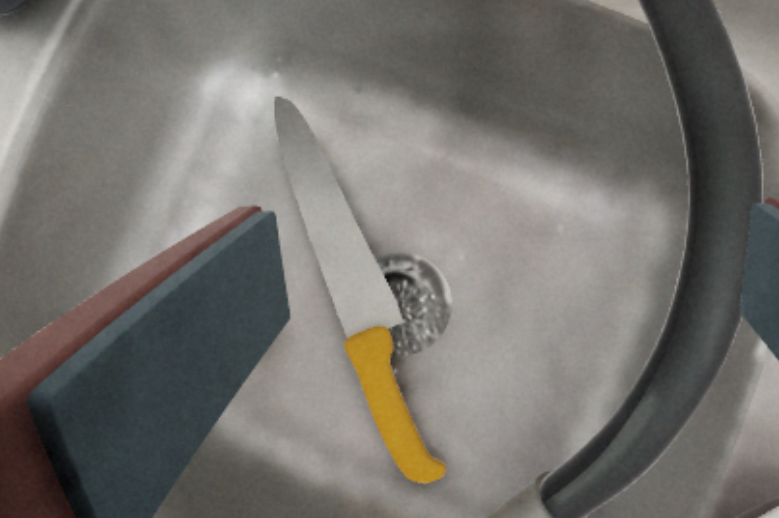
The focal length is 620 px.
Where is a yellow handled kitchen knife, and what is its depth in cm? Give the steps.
Position in the image: (300, 149)
Edges: (330, 297), (386, 278)
Span in the image = sqrt((386 - 330)**2 + (297 - 278)**2) = 59 px
Actual span ~ 5.3 cm
Depth = focal length * actual span / span in the image = 620 * 5.3 / 59 = 55.7 cm
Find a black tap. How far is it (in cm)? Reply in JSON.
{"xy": [638, 447], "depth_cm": 19.3}
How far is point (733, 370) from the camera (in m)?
0.361
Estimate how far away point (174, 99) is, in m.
0.489
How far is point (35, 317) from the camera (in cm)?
40.9
